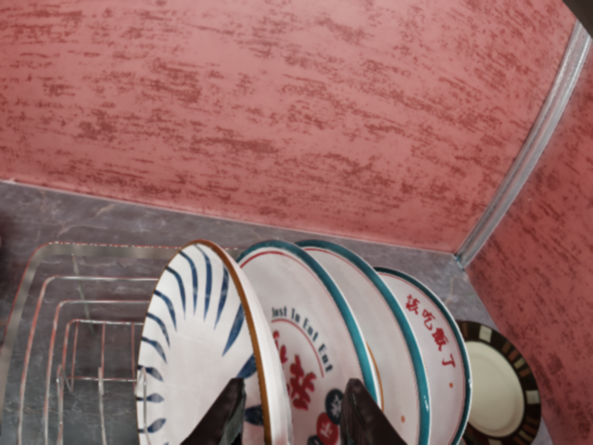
Is the separation between the wire dish rack at (130, 249) and the tool tip below 5.1 inches? Yes or no?
No
If I'm the end effector, what's the offset to the spot at pixel (412, 70) from my fingertips? A rough figure will do.
7 inches right, 6 inches up and 15 inches forward from the fingertips.
How far is the spot at pixel (44, 222) displaced sideways from the gripper fingers? A rough figure will do.
14 inches left, roughly.
Robot self-check: advance 4 inches in gripper direction; still short of the spot at pixel (334, 259)? Yes or no?
No
